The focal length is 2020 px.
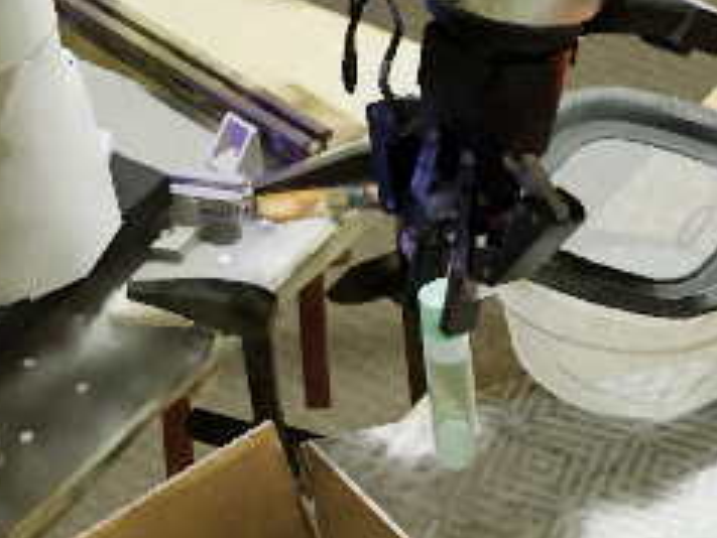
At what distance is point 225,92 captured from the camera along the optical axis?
49.55 inches

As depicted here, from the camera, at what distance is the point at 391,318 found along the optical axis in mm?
2448

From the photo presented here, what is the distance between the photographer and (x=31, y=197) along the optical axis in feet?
3.531

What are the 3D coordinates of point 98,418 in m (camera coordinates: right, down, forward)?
(-0.141, 0.081, 1.096)

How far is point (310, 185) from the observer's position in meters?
1.205

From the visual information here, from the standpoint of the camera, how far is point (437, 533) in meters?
1.073

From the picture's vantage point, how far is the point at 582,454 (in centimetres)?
110.7

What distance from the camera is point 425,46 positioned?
37.21 inches

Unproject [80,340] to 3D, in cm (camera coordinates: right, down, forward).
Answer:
(-15.8, 4.0, 114.4)

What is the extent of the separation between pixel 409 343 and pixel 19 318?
1.006 feet

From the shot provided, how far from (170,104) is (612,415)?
36.7 centimetres

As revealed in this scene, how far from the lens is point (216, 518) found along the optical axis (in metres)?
0.775

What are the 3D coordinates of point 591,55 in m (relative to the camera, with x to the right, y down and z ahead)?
(0.325, -0.297, 2.808)

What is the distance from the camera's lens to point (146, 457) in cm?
230.9
